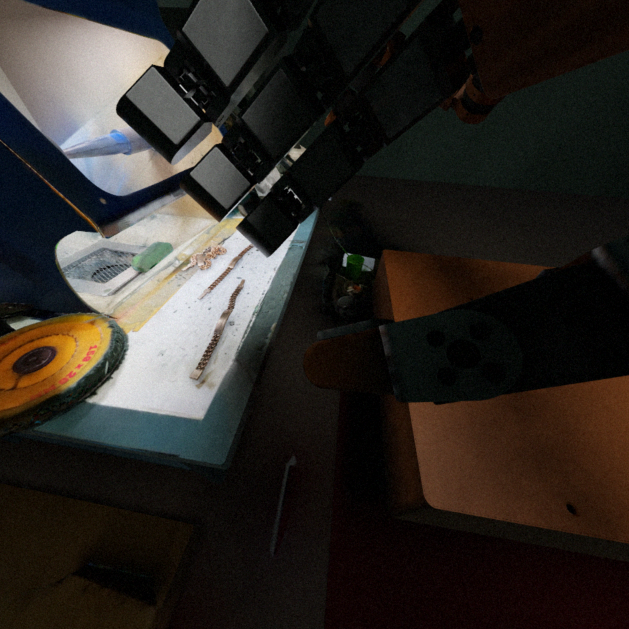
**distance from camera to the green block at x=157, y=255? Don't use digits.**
Forty-seven centimetres.

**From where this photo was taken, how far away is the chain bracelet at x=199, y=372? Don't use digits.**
Twenty-six centimetres.

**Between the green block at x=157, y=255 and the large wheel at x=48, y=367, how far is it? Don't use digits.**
Thirty centimetres.

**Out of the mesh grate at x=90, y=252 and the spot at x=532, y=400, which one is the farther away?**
The mesh grate at x=90, y=252.

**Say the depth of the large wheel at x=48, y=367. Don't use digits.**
Twenty-four centimetres.

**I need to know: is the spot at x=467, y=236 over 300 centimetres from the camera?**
No.

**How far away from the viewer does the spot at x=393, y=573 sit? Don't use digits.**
Forty-three centimetres.

